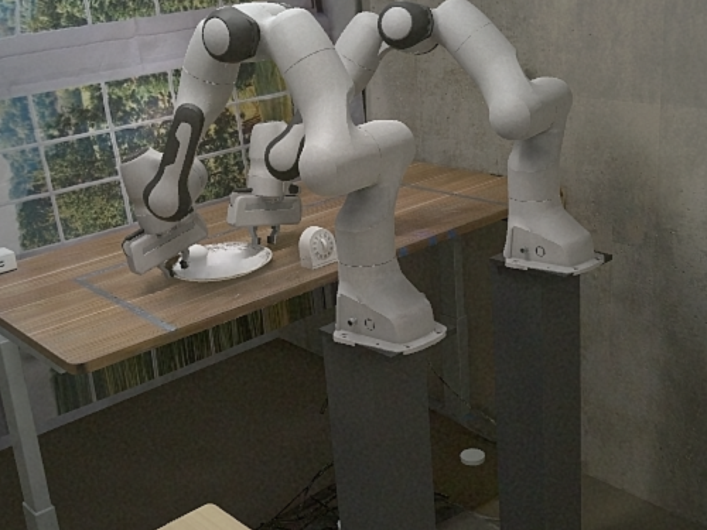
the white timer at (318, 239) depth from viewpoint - 2.18 m
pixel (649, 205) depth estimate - 2.47 m
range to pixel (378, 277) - 1.75 m
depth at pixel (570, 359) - 2.20 m
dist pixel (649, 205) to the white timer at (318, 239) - 0.90 m
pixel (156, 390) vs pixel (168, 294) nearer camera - Pixel (168, 294)
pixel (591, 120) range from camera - 2.54 m
